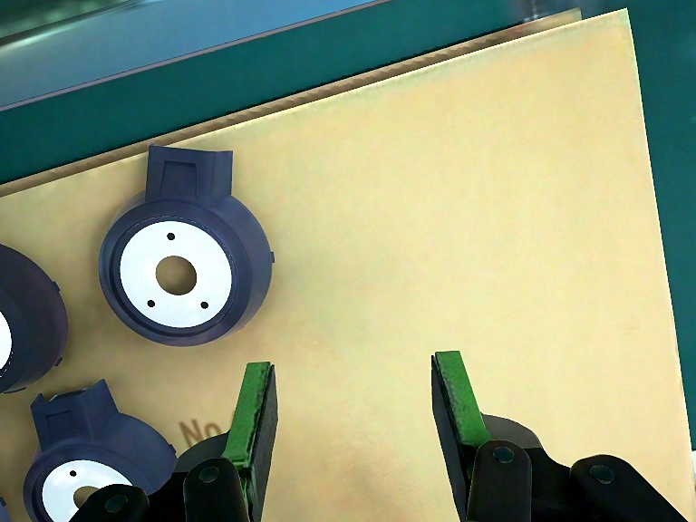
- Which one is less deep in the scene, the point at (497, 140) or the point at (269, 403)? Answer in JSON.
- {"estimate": "point at (269, 403)"}
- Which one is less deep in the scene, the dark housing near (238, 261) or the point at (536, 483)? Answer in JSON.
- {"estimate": "point at (536, 483)"}
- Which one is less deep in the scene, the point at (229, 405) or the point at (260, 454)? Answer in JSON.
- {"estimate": "point at (260, 454)"}
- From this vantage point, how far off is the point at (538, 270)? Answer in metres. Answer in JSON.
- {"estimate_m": 0.290}
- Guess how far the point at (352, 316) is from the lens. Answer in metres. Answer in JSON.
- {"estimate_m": 0.299}
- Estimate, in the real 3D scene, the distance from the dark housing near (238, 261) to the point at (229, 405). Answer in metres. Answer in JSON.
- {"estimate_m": 0.108}
